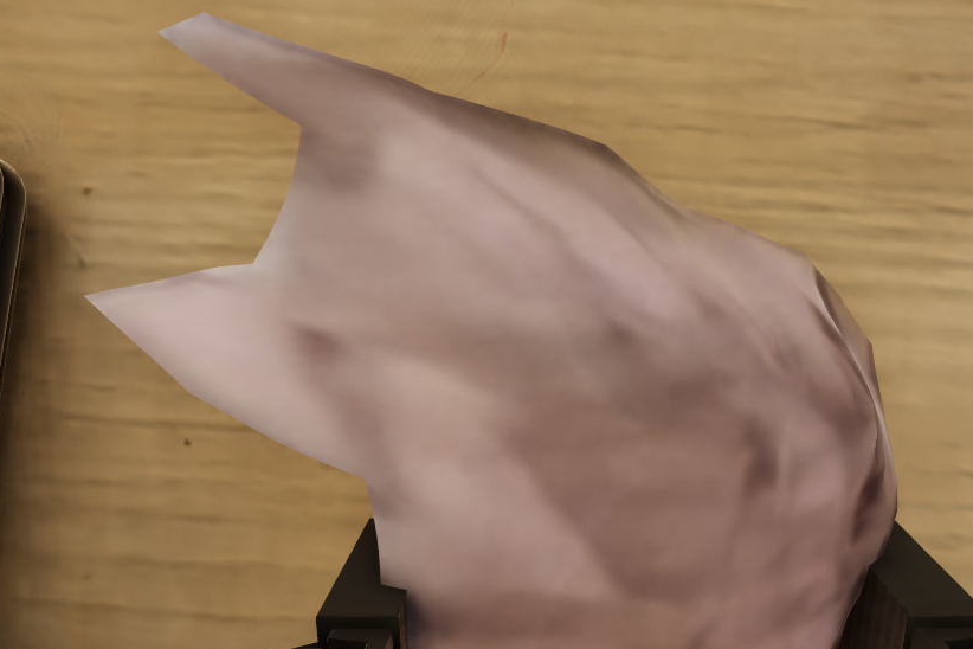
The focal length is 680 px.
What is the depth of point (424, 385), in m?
0.064
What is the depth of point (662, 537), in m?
0.062
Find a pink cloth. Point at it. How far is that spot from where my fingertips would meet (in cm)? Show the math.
Where the fingertips would meet: pixel (629, 591), depth ≈ 8.4 cm
Pink cloth: pixel (535, 294), depth ≈ 5.7 cm
Forward = object depth - fingertip depth = 5.7 - 8.4 = -2.7 cm
Right of the fingertips ≈ -1.1 cm
Down from the fingertips ≈ -3.4 cm
Straight-line distance = sqrt(forward^2 + right^2 + down^2) = sqrt((-2.7)^2 + (-1.1)^2 + (-3.4)^2) = 4.5 cm
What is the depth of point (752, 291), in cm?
6.9
